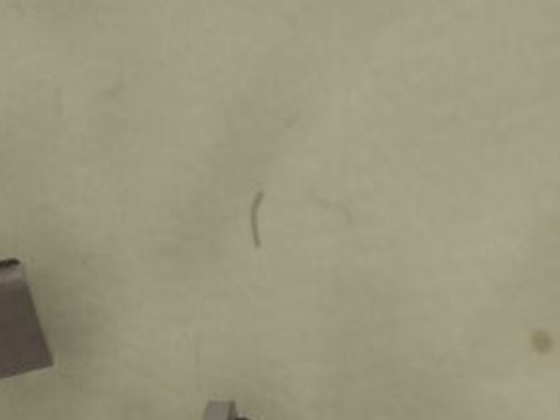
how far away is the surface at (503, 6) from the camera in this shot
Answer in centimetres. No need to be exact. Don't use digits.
Twelve centimetres.
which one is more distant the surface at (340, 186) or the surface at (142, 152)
The surface at (142, 152).
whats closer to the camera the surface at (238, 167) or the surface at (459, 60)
The surface at (459, 60).
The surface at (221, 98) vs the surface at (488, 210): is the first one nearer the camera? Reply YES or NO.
NO.
